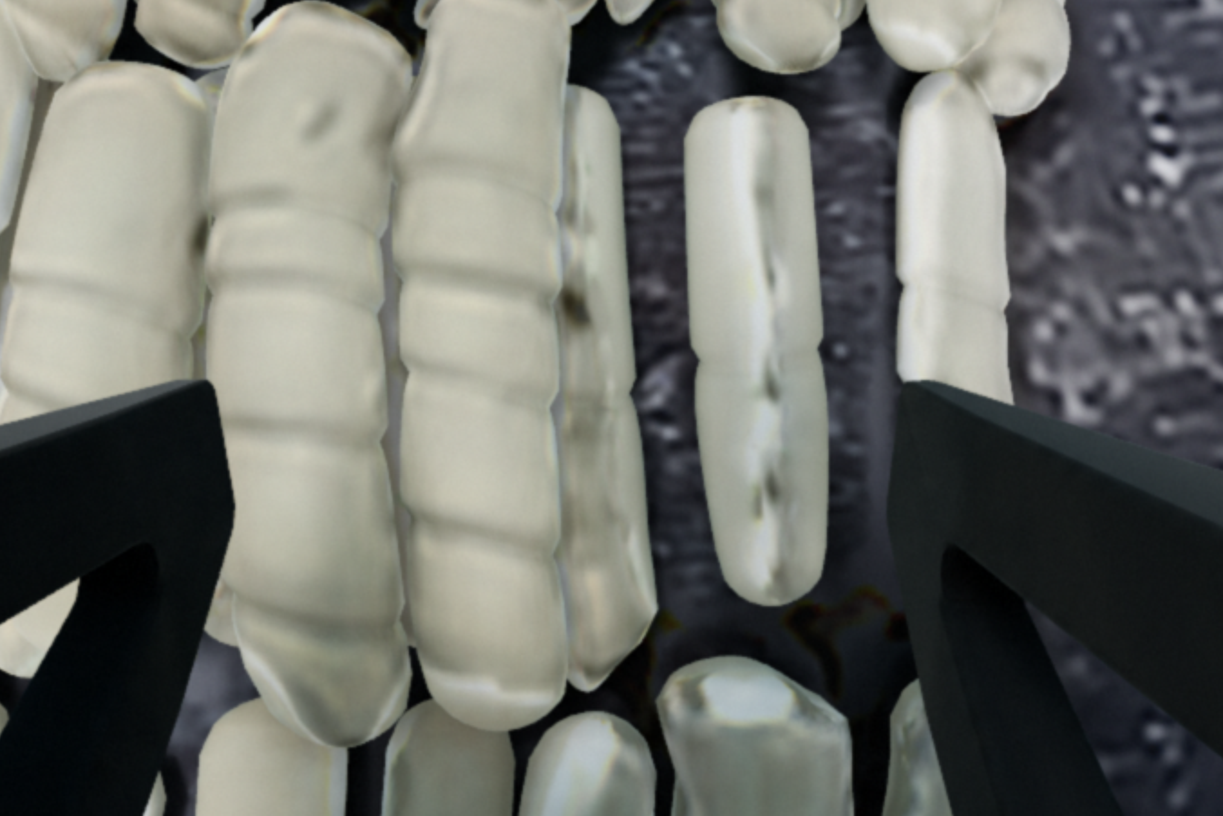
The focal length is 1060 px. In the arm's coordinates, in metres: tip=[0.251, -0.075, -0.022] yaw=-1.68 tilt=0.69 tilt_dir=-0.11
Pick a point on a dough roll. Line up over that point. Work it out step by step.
Dough roll: pixel (467, 288)
Going straight down, the gripper lands at: (581, 493)
Error right in the picture: about -0.015 m
Error up in the picture: about 0.025 m
Picture right, in the arm's axes = (cos(yaw), sin(yaw)) = (cos(-1.68), sin(-1.68)) = (-0.109, -0.994)
Picture up, in the arm's axes = (-sin(yaw), cos(yaw)) = (0.994, -0.109)
Move = error right * picture right + error up * picture up = -0.015 * (-0.109, -0.994) + 0.025 * (0.994, -0.109) = (0.026, 0.012) m
Target = tip + move = (0.251, -0.075) + (0.026, 0.012) = (0.277, -0.063) m
Distance to move = sqrt(0.026^2 + 0.012^2) = 0.029 m
Already lined up (within 0.02 m)? 0.029 >= 0.02, so no
